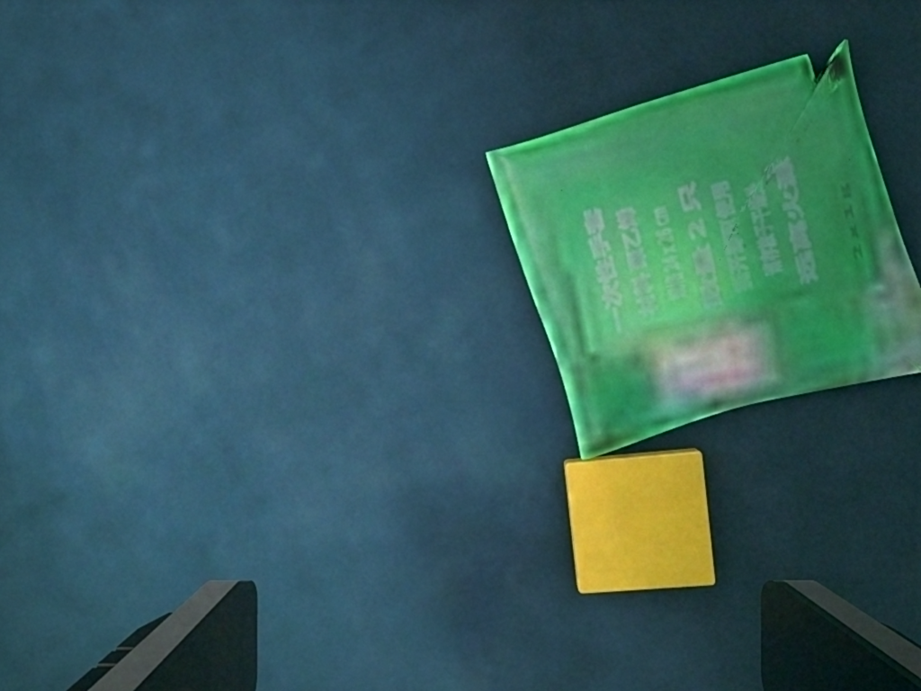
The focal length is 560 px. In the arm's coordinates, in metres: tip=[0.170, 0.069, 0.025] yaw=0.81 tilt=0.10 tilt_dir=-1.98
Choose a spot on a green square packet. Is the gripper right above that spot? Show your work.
Green square packet: at (726, 273)
Spot straight below the gripper: (509, 516)
Gap right in the image ≈ 0.055 m
Gap up in the image ≈ 0.067 m
Image right, in the arm's axes = (cos(yaw), sin(yaw)) = (cos(0.81), sin(0.81)) = (0.689, 0.724)
Image up, in the arm's axes = (-sin(yaw), cos(yaw)) = (-0.724, 0.689)
Move = gap right × image right + gap up × image up = 0.055 × (0.689, 0.724) + 0.067 × (-0.724, 0.689) = (-0.011, 0.086) m
Goal = tip + move = (0.170, 0.069) + (-0.011, 0.086) = (0.159, 0.155) m
Distance to move = √((-0.011)² + 0.086²) = 0.087 m
Lined up (within 0.02 m)? 0.087 ≥ 0.02, so no
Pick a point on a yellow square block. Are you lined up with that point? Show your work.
Yellow square block: at (639, 505)
Spot straight below the gripper: (509, 516)
Gap right in the image ≈ 0.034 m
Gap up in the image ≈ 0.006 m
Image right, in the arm's axes = (cos(yaw), sin(yaw)) = (cos(0.81), sin(0.81)) = (0.689, 0.724)
Image up, in the arm's axes = (-sin(yaw), cos(yaw)) = (-0.724, 0.689)
Move = gap right × image right + gap up × image up = 0.034 × (0.689, 0.724) + 0.006 × (-0.724, 0.689) = (0.019, 0.029) m
Goal = tip + move = (0.170, 0.069) + (0.019, 0.029) = (0.189, 0.098) m
Distance to move = √(0.019² + 0.029²) = 0.035 m
Lined up (within 0.02 m)? 0.035 ≥ 0.02, so no
